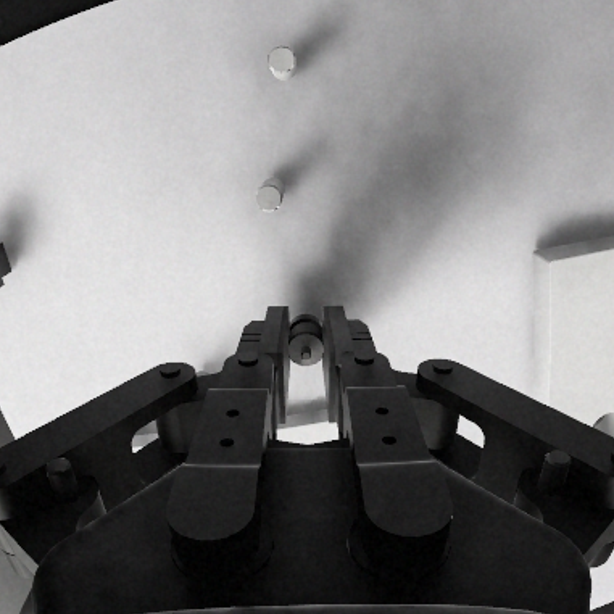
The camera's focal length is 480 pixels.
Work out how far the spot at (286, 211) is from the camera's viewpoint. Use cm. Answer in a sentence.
The camera is 15.7 cm from the spot at (286, 211).
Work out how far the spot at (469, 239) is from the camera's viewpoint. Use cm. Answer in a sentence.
The camera is 16.1 cm from the spot at (469, 239).
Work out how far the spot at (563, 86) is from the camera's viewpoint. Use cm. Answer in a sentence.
The camera is 14.1 cm from the spot at (563, 86).
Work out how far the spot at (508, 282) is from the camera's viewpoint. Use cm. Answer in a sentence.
The camera is 16.6 cm from the spot at (508, 282).
